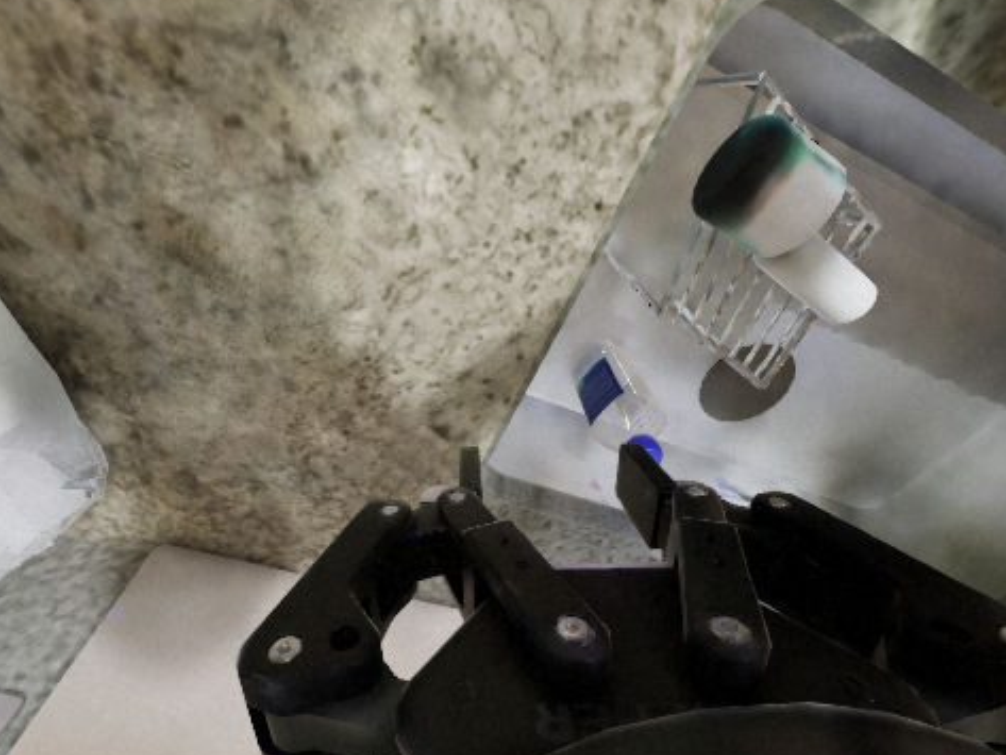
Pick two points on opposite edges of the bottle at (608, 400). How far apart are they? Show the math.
Physical span ≈ 7.0 cm
Edge pixels: (585, 415), (643, 378)
Span in pixels = √((643 - 585)² + (415 - 378)²) = 69 px
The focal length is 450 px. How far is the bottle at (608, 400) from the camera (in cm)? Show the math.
Depth = focal length · physical span / span in pixels = 450 · 7.0 / 69 = 45.7 cm
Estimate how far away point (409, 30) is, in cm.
19.5
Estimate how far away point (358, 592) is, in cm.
9.5
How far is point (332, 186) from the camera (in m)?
0.232
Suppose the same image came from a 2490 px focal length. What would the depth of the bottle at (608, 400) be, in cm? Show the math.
Depth = focal length · physical span / span in pixels = 2490 · 7.0 / 69 = 252.6 cm
